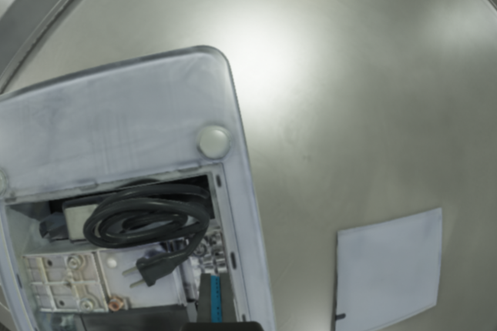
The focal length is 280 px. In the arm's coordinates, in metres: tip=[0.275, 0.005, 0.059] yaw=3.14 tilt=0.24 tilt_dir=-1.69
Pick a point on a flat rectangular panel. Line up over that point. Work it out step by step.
Flat rectangular panel: at (407, 267)
Where the gripper would land: (211, 262)
Offset right in the image ≈ 0.289 m
Offset up in the image ≈ -0.077 m
Image right, in the arm's axes = (cos(yaw), sin(yaw)) = (cos(3.14), sin(3.14)) = (-1.000, 0.002)
Image up, in the arm's axes = (-sin(yaw), cos(yaw)) = (-0.002, -1.000)
Move = offset right · image right + offset up · image up = 0.289 · (-1.000, 0.002) + (-0.077) · (-0.002, -1.000) = (-0.289, 0.078) m
Target = tip + move = (0.275, 0.005) + (-0.289, 0.078) = (-0.014, 0.083) m
Length of the move = √((-0.289)² + 0.078²) = 0.299 m
Lined up to begin with (within 0.02 m)? 0.299 ≥ 0.02, so no
